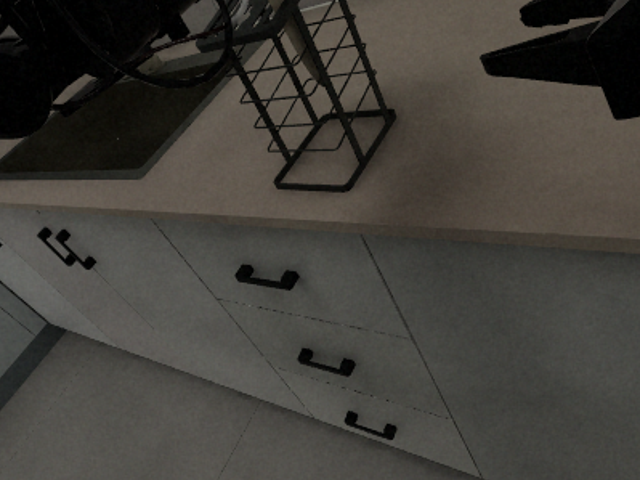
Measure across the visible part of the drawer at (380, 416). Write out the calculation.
Physical size ≈ 37.1 cm
Opposite edges: (285, 383), (468, 448)
Size in the image = √((468 - 285)² + (448 - 383)²) = 194 px
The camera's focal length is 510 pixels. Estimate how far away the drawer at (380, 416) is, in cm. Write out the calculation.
Depth = focal length · physical size / size in the image = 510 · 37.1 / 194 = 97.5 cm
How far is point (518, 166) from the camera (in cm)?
47.8
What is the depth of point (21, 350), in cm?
190.8
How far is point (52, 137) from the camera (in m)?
1.38
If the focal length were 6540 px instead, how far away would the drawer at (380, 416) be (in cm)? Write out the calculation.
Depth = focal length · physical size / size in the image = 6540 · 37.1 / 194 = 1250.7 cm
